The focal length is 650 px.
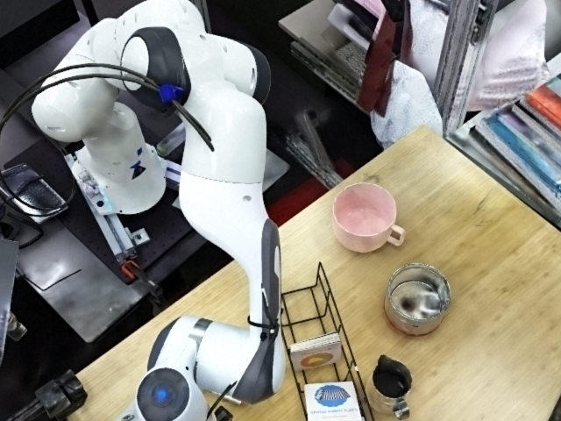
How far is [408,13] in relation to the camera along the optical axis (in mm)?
1577

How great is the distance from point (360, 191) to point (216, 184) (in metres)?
0.570

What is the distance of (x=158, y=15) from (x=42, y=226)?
2.357ft

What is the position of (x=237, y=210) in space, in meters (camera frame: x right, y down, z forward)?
(-0.054, -0.001, 0.829)

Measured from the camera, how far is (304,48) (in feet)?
6.419

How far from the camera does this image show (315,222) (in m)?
1.367

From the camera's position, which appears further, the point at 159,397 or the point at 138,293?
the point at 138,293

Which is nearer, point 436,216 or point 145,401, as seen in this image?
point 145,401

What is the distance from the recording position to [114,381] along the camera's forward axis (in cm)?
120.0

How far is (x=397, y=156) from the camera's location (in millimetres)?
1451

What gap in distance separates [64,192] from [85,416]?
533 mm

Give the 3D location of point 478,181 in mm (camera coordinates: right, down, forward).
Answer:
(431, -62, 1403)

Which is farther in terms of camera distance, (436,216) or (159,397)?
(436,216)

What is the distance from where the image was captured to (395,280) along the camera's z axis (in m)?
1.221

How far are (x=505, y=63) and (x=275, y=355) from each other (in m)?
0.952

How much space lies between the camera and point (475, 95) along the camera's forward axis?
1515mm

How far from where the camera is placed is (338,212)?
4.414ft
